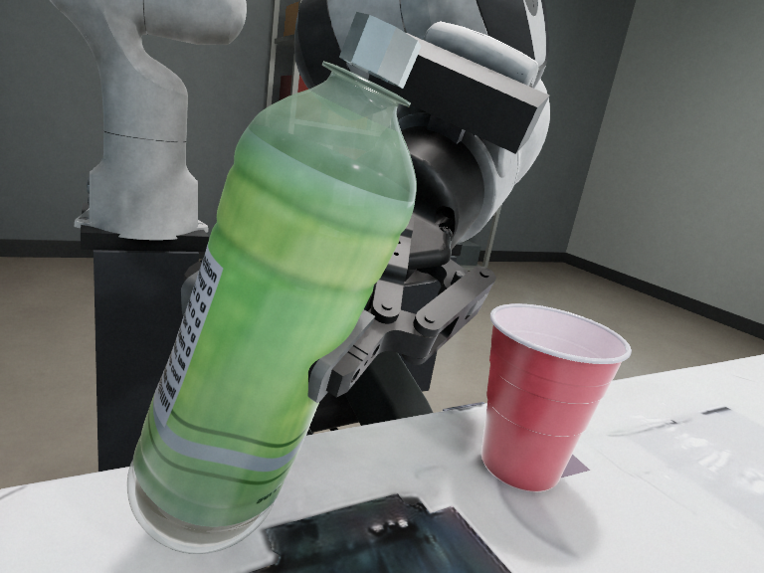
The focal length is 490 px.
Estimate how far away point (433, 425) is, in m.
0.41
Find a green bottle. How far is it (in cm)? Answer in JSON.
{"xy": [238, 437], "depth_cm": 18.2}
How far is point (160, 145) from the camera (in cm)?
69.8
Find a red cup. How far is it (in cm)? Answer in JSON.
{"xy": [520, 441], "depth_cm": 33.1}
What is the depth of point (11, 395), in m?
1.57
